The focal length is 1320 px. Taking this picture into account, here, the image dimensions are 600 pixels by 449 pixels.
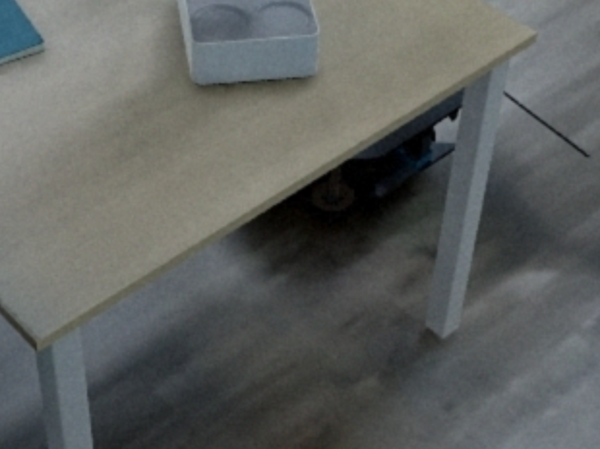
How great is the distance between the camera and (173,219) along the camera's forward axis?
1.861m

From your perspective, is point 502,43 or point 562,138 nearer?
point 502,43

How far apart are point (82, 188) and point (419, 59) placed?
607 mm

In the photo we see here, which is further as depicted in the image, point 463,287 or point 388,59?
point 463,287

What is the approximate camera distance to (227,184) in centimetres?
191.6

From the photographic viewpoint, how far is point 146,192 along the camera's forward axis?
6.224ft

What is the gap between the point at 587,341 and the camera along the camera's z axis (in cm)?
273.5

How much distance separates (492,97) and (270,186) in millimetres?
547

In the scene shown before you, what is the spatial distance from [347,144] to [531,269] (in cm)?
99.7

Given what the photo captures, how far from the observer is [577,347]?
2.723m

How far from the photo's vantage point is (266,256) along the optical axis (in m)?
2.857

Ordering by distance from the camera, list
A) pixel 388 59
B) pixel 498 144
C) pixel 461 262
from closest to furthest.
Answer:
pixel 388 59, pixel 461 262, pixel 498 144

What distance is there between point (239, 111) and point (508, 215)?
111.0 centimetres

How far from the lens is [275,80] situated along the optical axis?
82.30 inches

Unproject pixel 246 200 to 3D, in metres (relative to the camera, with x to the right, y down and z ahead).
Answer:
(-0.077, -0.035, 1.895)

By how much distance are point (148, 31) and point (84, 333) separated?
0.772 metres

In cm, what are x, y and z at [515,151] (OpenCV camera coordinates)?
(50.6, -17.2, 313.3)

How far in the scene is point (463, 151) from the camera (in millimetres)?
2383

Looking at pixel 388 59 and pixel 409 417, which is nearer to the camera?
pixel 388 59

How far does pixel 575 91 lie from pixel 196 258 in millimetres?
1091

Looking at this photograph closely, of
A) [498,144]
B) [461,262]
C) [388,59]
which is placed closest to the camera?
[388,59]

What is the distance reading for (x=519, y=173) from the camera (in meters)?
3.081

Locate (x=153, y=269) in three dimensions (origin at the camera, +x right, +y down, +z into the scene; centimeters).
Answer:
(-19.9, 6.2, 179.3)
